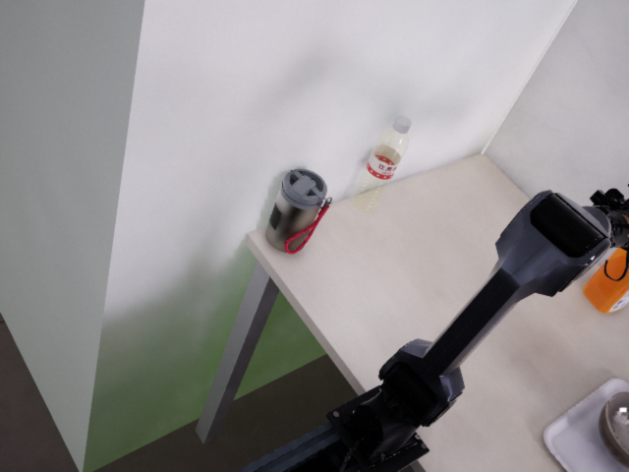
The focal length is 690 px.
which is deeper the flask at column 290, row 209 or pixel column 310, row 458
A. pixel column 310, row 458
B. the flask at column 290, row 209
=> B.
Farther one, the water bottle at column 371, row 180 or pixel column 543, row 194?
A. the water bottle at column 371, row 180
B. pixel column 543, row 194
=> A.
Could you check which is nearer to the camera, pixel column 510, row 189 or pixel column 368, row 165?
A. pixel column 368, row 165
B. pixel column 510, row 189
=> A.
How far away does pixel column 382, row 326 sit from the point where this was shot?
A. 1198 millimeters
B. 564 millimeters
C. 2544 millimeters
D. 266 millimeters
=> A.
